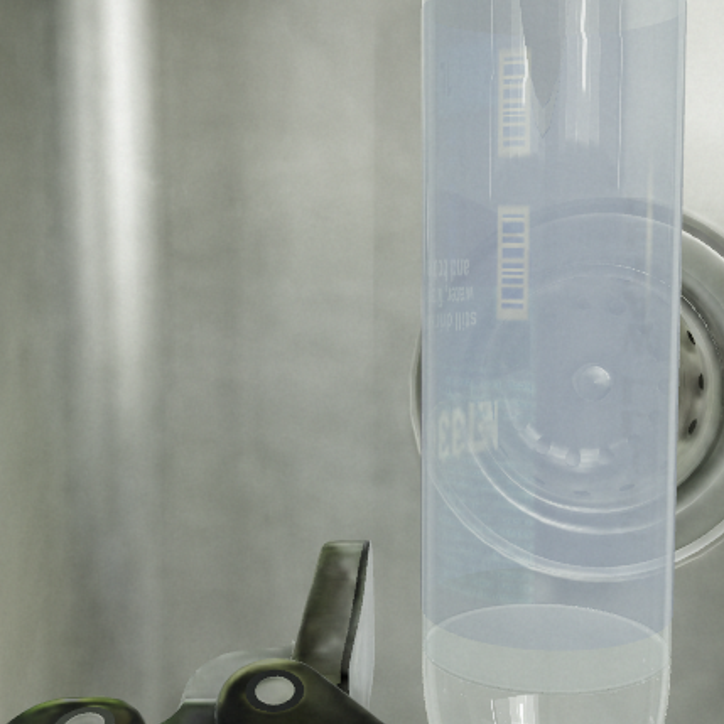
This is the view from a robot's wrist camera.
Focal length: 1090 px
The range from the camera to the clear water bottle at (564, 475) is 27 centimeters.
Measured from the camera, the surface at (286, 46) is 33 centimeters away.
In this image, the depth of the surface at (156, 103) is roughly 34 centimeters.
Measured in 3D, the distance from the clear water bottle at (564, 475) to the surface at (286, 46) is 16 centimeters.
In the real scene, the surface at (156, 103) and the surface at (16, 578) are separated by 15 centimeters, point to point.
The distance between the lens and the surface at (91, 459) is 34 centimeters.
